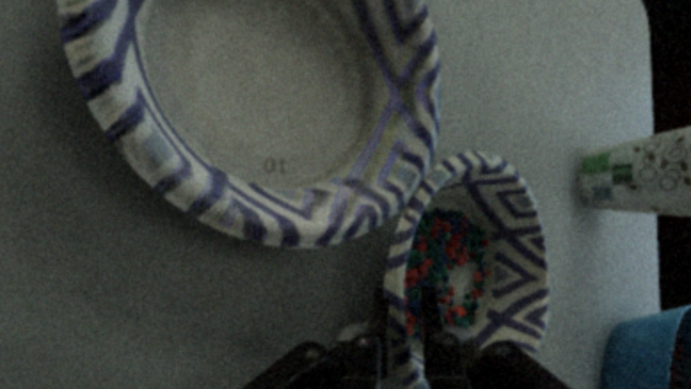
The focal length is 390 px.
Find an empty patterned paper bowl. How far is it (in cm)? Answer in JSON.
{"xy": [325, 100], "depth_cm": 19.6}
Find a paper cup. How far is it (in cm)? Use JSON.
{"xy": [677, 173], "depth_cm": 31.5}
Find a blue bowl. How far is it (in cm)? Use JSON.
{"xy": [624, 359], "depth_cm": 39.2}
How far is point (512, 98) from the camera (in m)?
0.31
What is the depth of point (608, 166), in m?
0.36
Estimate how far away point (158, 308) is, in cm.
14.7
